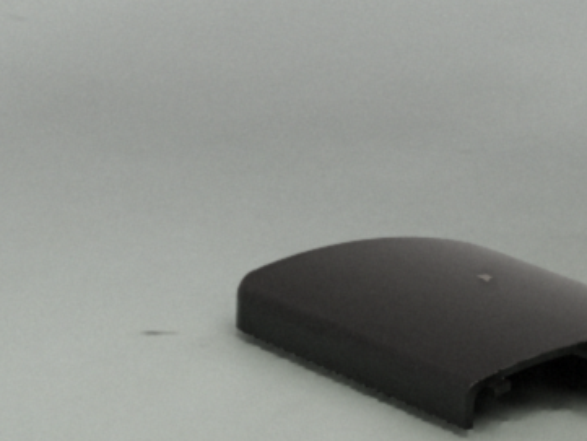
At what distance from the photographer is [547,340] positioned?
48.6cm

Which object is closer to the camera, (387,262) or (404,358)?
(404,358)

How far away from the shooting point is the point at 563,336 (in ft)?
1.599

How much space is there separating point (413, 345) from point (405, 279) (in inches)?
0.91

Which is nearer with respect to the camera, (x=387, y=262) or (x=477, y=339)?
(x=477, y=339)

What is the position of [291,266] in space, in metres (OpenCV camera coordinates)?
(0.000, 0.006, 0.524)

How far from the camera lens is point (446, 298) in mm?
505

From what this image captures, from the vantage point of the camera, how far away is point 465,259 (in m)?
0.524

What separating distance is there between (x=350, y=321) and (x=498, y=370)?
0.095 ft

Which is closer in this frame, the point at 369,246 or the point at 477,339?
the point at 477,339

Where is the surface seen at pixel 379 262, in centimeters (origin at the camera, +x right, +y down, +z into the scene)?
(1.0, 0.5, 52.2)

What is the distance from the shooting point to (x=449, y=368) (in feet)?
1.587

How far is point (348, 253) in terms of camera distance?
52.7cm

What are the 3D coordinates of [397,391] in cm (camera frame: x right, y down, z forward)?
(1.2, 2.0, 49.1)

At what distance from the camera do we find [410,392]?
488mm

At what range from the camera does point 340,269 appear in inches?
20.49

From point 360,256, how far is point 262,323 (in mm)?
17

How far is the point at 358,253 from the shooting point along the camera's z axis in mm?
527
